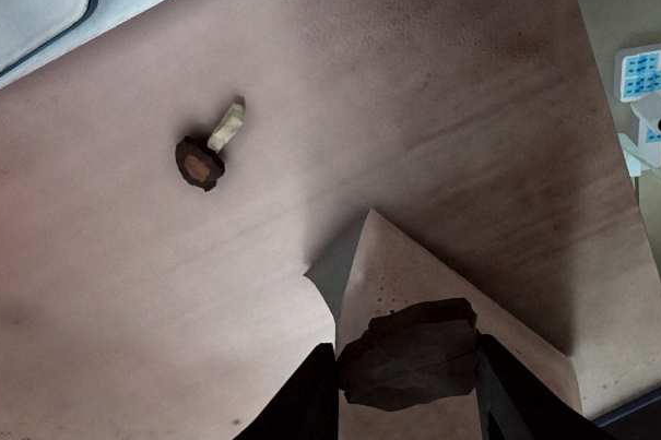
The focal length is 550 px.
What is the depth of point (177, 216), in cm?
28.1
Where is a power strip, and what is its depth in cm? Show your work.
Position in the image: (640, 61)
Edge pixels: (646, 45), (653, 89)
Apparent span = √((653 − 646)² + (89 − 45)²) = 45 px
True span ≈ 6.7 cm
Distance = focal length × true span / apparent span = 550 × 6.7 / 45 = 81.9 cm
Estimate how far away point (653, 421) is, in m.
0.39
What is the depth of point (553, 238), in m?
0.30
